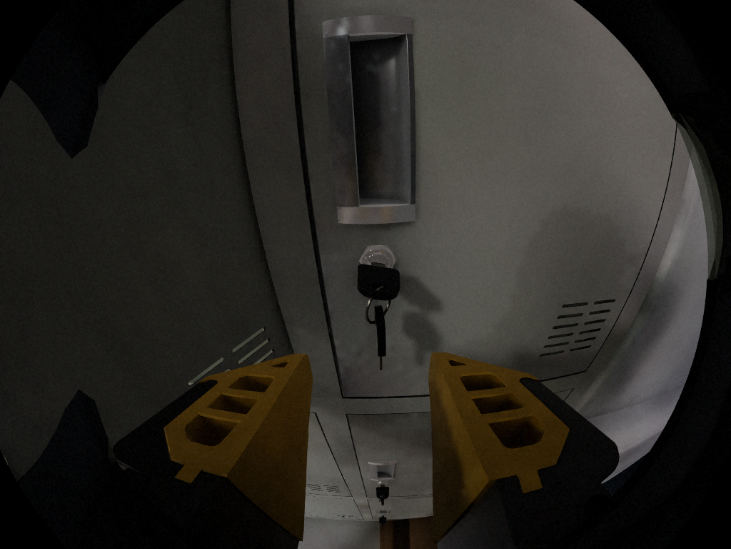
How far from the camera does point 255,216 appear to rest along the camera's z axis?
0.15 meters

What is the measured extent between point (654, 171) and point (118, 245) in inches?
12.65

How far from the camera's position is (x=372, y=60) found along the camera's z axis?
0.362 feet

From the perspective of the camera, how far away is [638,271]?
0.16m

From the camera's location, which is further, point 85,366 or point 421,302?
point 421,302

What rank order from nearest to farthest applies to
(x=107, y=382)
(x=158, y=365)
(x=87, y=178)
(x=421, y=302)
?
(x=87, y=178)
(x=107, y=382)
(x=158, y=365)
(x=421, y=302)

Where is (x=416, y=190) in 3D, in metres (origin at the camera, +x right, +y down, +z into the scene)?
(0.026, -0.043, 0.137)

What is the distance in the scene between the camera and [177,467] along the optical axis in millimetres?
31

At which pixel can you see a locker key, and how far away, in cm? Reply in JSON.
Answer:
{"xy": [387, 287], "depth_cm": 13.6}

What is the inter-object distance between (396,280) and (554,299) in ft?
0.42

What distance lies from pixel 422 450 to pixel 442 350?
0.21 metres

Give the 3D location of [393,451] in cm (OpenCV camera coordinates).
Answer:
(3.7, 23.1, 31.4)

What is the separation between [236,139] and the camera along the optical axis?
0.404 ft

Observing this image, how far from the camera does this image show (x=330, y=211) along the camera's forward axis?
0.14 m

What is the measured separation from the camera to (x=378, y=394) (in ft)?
0.77

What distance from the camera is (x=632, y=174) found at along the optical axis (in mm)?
117

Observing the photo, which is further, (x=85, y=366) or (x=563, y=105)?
(x=563, y=105)

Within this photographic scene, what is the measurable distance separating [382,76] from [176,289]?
148 millimetres
